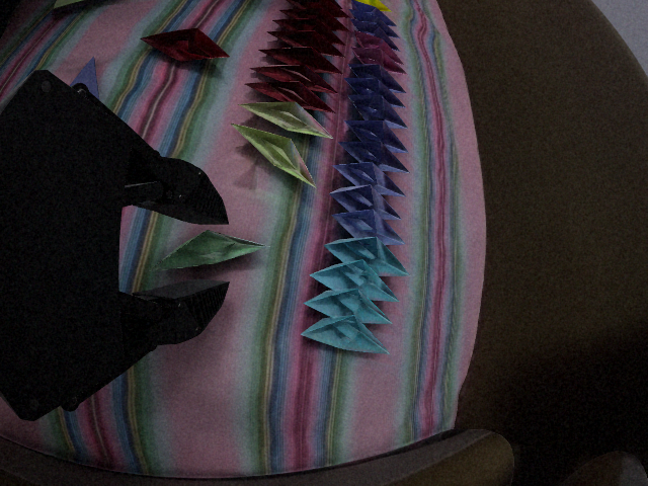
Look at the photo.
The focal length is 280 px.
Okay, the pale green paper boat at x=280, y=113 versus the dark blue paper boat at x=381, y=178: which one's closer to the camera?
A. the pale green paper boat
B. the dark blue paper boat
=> A
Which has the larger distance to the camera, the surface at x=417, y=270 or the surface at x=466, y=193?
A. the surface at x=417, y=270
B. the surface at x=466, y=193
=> B
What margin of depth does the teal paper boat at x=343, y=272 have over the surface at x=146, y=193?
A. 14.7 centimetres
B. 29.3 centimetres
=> A
